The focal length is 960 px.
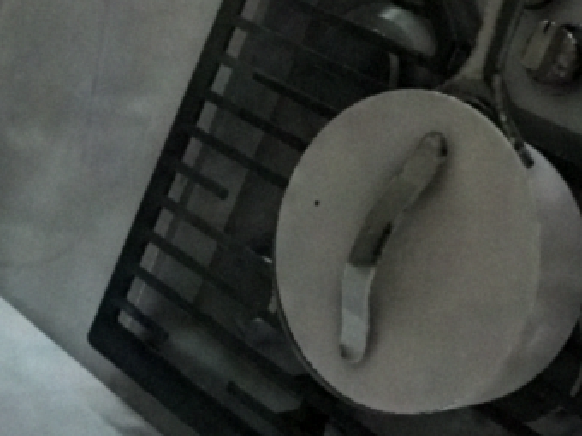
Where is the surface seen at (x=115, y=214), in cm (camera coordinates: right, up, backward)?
(-17.5, 0.4, -100.4)

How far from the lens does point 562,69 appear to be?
67.0cm

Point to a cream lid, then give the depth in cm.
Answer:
(421, 212), 58.1 cm

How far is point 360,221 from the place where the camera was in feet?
2.01

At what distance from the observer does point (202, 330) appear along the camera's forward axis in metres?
0.94

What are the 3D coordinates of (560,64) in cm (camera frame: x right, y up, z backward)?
(19.3, 11.1, -67.1)

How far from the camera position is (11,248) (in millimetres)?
1102

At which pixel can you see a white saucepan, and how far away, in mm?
(557,282), 567 mm

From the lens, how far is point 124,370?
0.91m

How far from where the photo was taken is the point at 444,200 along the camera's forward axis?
0.57 m

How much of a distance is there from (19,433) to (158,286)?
0.17 m

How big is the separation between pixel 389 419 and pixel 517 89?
0.966ft

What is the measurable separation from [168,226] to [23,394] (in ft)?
0.65

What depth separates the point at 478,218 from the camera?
0.56 metres

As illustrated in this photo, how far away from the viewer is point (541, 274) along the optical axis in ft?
1.80

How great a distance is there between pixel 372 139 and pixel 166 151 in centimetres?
33.3
